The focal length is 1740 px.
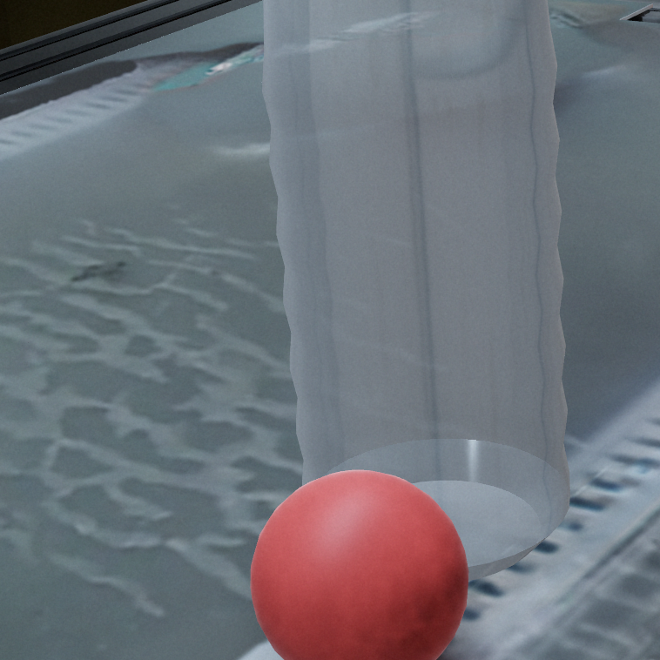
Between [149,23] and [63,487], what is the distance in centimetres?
52.1

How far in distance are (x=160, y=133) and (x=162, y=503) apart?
318 mm

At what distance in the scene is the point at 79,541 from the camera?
41.8cm

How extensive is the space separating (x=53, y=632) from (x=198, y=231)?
0.821 ft

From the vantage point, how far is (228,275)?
569mm

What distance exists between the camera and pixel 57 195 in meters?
0.66

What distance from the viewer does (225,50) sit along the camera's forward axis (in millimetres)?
842

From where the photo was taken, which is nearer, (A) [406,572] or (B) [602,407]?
(A) [406,572]

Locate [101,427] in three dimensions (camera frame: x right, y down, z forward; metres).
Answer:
(-0.062, 0.026, 0.474)

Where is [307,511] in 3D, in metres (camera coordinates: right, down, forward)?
(-0.004, 0.035, 0.337)

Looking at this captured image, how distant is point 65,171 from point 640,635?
0.39 metres

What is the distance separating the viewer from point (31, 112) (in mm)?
768

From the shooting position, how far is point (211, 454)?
454mm

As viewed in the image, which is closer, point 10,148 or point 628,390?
point 628,390

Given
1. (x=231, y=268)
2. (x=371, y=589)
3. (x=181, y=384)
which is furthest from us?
(x=231, y=268)

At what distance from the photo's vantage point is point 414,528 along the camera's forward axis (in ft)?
1.09

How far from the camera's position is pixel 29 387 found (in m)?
0.50
